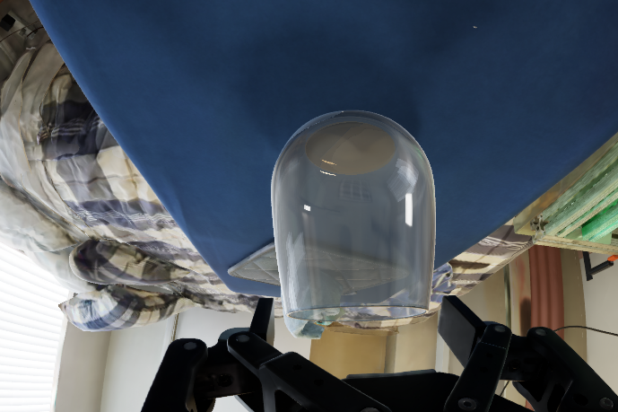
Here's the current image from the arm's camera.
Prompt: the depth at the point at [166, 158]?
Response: The point at [166, 158] sits about 21.7 cm away.

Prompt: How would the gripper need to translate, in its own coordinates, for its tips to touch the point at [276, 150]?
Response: Should be 4.6 cm to the left, 8.2 cm up and 5.6 cm forward.

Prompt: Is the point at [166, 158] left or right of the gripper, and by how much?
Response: 12.9 cm to the left, approximately.

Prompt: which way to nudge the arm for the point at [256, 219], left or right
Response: Left for the point at [256, 219].

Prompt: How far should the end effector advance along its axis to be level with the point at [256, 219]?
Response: Still 15.0 cm.

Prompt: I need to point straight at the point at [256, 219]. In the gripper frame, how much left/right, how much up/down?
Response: Aligning the claw with the point at [256, 219] in the gripper's own frame takes 7.5 cm to the left and 2.0 cm up.

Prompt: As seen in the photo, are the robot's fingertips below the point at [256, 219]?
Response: Yes.

